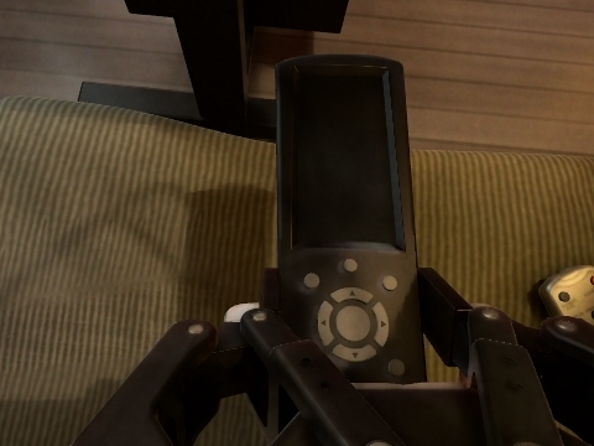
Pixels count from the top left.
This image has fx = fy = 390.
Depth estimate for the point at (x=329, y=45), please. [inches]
38.5in
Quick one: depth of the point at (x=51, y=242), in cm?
29.2cm
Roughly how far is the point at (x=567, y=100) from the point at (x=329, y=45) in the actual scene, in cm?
58.5cm
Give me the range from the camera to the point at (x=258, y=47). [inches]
37.7in
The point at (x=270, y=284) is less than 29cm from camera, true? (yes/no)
Yes
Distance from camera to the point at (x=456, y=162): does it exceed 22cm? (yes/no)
Yes
